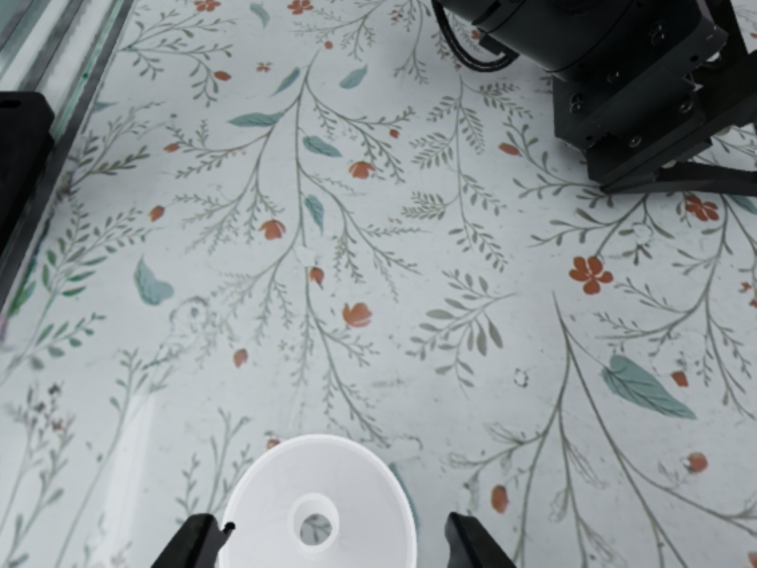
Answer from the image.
Which is closer to the hand's fingertips, pixel <349, 357> or pixel <246, 52>? Reply in plain English. Answer: Pixel <349, 357> is the nearer one.
What forward distance along the gripper's axis separates the fingertips from pixel <274, 380>? Reply in plain English. Answer: About 85 millimeters.
Does aligning the hand with pixel <274, 380> involve moving right? Answer: No.
